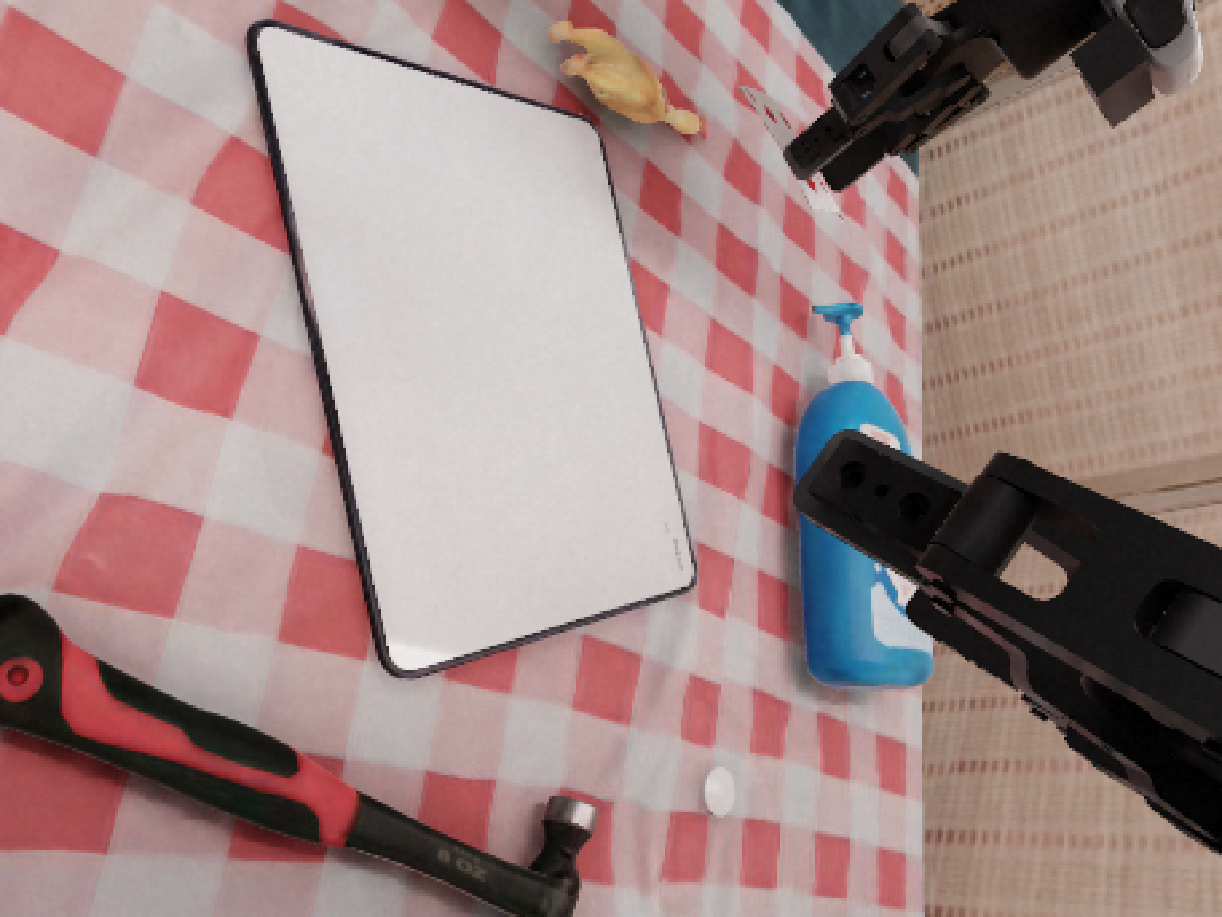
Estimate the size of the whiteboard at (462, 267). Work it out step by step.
True span ≈ 30.7 cm
Edges: (419, 64), (542, 637)
Span in the image = √((542 - 419)² + (637 - 64)²) = 586 px
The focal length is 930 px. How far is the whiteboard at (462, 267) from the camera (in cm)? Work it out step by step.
Depth = focal length × true span / span in the image = 930 × 30.7 / 586 = 48.7 cm
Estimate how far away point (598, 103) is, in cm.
60.3
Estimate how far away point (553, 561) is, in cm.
49.6
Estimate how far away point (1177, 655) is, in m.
0.132
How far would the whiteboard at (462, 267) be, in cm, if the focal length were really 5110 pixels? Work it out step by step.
Depth = focal length × true span / span in the image = 5110 × 30.7 / 586 = 267.7 cm
